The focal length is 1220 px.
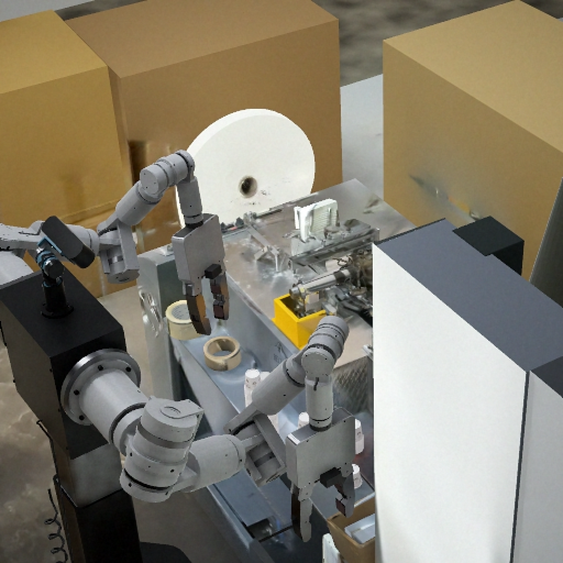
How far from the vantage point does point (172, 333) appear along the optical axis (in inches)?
135.96

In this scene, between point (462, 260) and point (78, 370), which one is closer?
point (462, 260)

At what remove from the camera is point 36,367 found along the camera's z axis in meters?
2.552

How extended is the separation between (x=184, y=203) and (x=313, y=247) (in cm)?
52.2

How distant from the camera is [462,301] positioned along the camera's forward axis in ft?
6.693

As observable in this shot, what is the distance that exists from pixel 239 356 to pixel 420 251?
4.113ft

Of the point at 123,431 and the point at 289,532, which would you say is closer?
the point at 123,431

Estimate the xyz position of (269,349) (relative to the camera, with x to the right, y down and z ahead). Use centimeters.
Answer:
(-3.0, 17.7, 321.0)

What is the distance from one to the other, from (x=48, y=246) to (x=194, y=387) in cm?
126.2

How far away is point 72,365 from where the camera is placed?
2.476m

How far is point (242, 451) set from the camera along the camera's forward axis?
2.550 meters

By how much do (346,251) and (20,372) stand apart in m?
1.103

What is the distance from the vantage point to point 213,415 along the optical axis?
379.2cm

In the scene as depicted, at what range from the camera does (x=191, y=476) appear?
2417 millimetres

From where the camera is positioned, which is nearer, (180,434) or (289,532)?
(180,434)

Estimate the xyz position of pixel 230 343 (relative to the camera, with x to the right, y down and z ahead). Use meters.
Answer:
(-0.141, 0.172, 3.377)

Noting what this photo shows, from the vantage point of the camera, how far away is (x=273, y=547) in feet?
11.549
